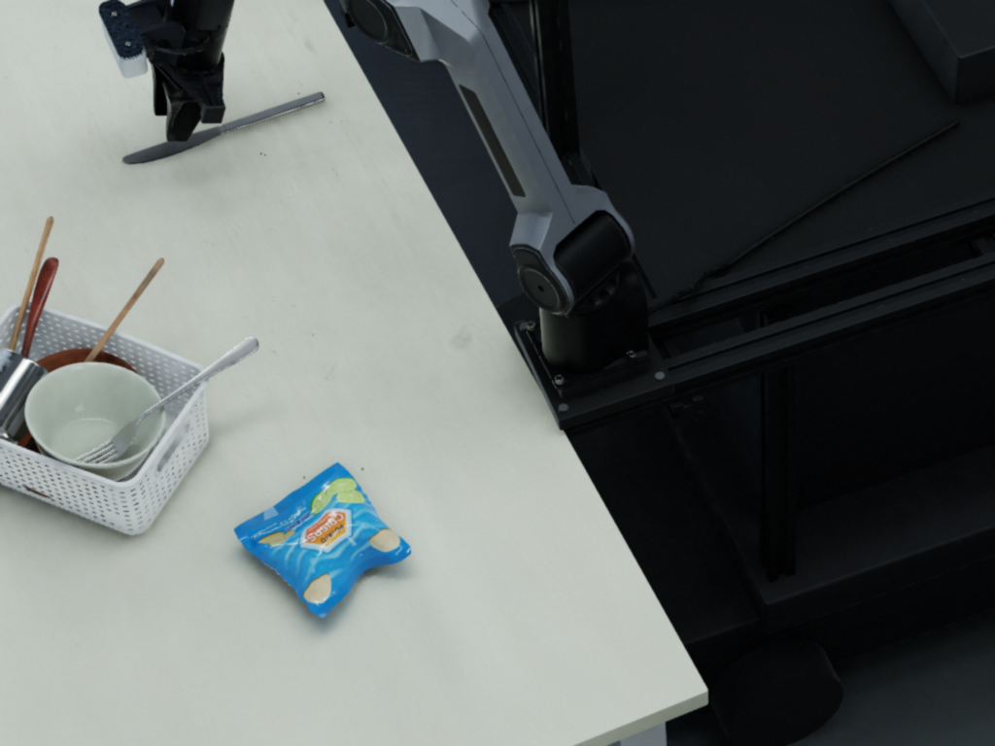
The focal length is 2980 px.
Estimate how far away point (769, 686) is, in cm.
325.6
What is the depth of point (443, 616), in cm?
260.6
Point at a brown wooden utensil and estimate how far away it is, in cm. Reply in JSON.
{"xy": [150, 277], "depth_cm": 270.9}
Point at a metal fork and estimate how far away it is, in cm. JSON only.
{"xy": [247, 350], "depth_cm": 267.1}
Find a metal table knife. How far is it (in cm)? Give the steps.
Location: (241, 123)
Endpoints: (125, 163), (324, 96)
Apparent span = sqrt((324 - 125)^2 + (163 - 96)^2) = 210 px
Actual span ≈ 21.0 cm
Depth = focal length * actual span / apparent span = 2980 * 21.0 / 210 = 298.0 cm
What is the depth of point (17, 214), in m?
2.938
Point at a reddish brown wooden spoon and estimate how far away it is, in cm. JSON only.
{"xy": [35, 309], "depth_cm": 273.3}
